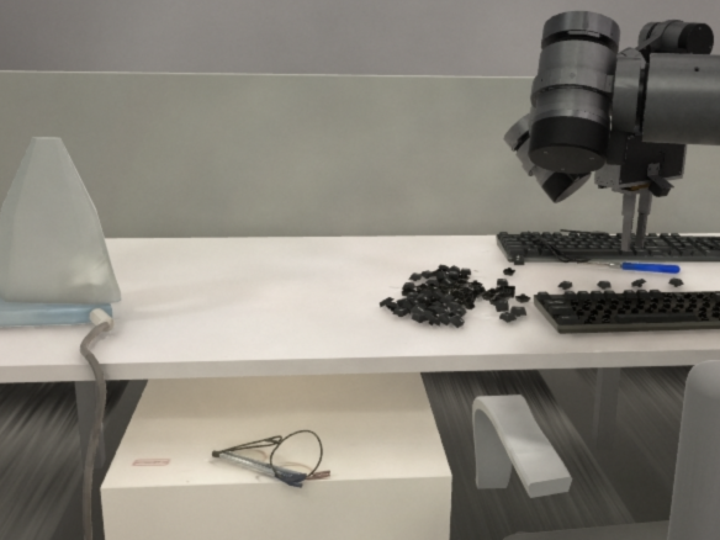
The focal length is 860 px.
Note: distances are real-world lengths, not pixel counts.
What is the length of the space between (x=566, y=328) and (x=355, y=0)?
6.797 ft

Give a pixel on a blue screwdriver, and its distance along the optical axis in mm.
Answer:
[657,266], 1417 mm

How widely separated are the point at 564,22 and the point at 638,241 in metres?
0.627

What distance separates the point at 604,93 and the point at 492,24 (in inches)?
91.33

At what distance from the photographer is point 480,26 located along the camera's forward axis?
297.7 cm

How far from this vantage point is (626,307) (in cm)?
121.4

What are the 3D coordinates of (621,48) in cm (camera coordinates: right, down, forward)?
(93.8, -79.3, 302.5)

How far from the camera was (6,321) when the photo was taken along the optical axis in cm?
116.1

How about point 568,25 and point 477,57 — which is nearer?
point 568,25

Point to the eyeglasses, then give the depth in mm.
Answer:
(286,477), 996 mm

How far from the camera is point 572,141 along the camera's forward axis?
76.3cm

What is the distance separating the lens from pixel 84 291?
3.873ft

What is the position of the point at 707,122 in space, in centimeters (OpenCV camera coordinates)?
(30.8, -13.1, 74.6)

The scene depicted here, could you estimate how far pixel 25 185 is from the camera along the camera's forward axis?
1.164 metres

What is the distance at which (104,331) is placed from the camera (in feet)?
3.726

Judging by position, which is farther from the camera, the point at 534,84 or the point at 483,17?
the point at 483,17

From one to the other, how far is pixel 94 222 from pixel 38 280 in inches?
4.34

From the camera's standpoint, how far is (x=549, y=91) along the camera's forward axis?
2.592 feet

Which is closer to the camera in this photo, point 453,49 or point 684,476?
point 684,476
